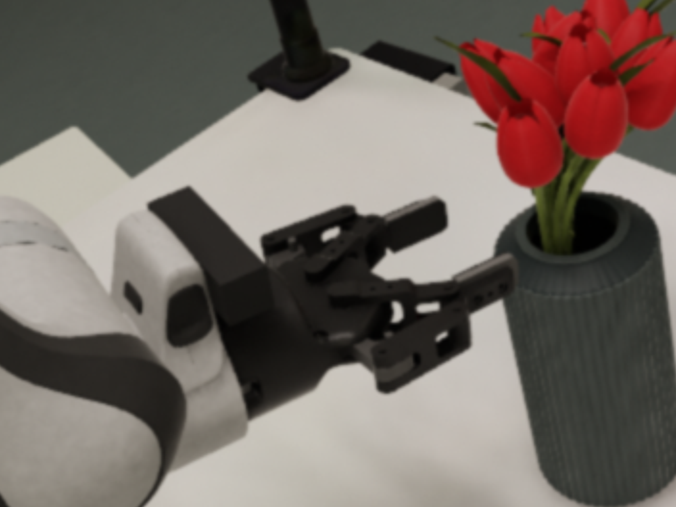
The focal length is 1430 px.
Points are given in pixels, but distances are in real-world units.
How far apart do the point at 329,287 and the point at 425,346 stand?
63 mm

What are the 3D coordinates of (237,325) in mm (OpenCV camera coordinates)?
(-51, 36, 720)

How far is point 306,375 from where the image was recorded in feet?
2.418

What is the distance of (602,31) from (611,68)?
93mm

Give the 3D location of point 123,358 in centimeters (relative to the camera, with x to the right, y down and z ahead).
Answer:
(-8.6, 4.2, 57.1)

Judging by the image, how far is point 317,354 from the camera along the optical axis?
2.409 ft

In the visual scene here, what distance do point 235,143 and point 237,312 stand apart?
2.238 feet

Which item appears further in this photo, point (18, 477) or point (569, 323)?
point (569, 323)

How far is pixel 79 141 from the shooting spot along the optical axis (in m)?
2.125

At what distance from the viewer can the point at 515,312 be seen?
0.838m

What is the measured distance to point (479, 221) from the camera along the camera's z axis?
117.3 centimetres

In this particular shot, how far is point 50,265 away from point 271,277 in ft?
0.496

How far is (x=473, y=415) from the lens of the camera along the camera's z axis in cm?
100.7

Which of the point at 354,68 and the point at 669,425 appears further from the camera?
the point at 354,68

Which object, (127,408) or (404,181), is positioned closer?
(127,408)

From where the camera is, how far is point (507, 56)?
760 millimetres

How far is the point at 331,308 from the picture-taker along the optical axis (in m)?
0.755
